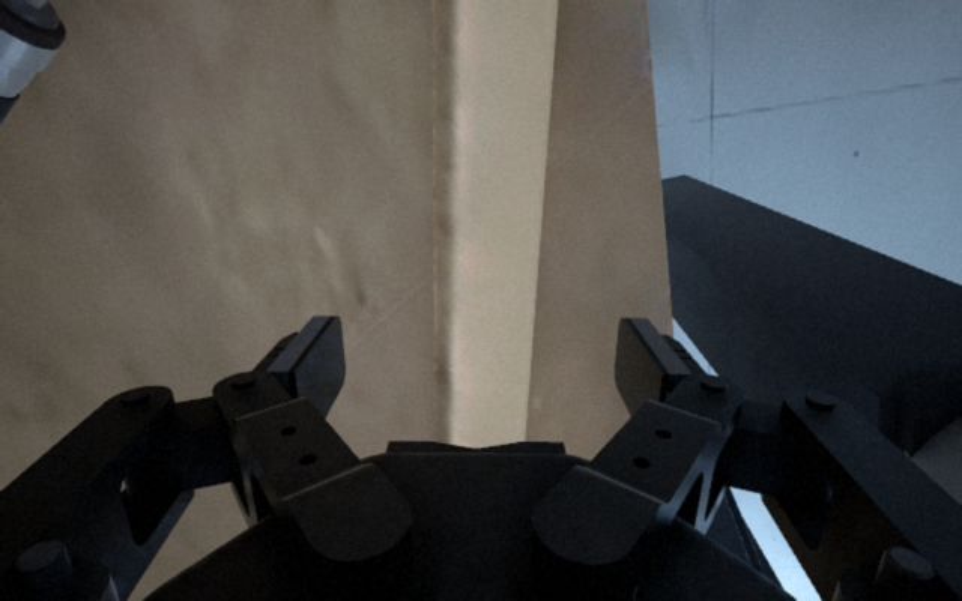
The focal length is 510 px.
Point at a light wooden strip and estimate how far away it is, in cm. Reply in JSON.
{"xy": [516, 36], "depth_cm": 23.3}
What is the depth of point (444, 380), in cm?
29.9
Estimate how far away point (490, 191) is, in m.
0.26
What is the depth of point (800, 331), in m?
0.40
